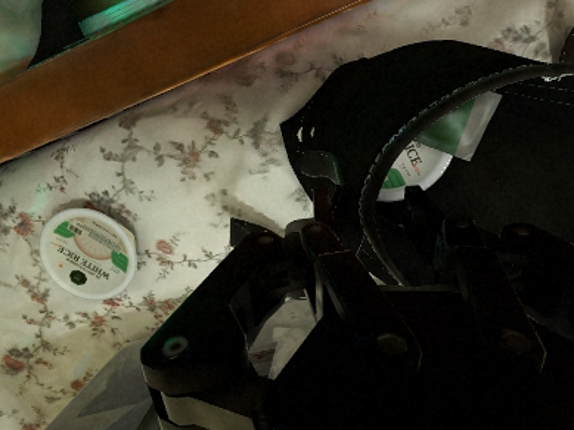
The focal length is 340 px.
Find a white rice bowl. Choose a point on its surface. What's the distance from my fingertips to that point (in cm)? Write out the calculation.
Where the fingertips would meet: pixel (364, 204), depth ≈ 17.1 cm
White rice bowl: pixel (81, 268), depth ≈ 48.0 cm
Ahead = object depth - fingertip depth = 48.0 - 17.1 = 30.9 cm
Right of the fingertips ≈ -34.2 cm
Down from the fingertips ≈ 10.2 cm
Total distance = √(ahead² + right² + down²) = √(30.9² + (-34.2)² + 10.2²) = 47.2 cm
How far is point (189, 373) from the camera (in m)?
0.07
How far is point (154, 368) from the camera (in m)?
0.07
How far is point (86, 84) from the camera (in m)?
0.33
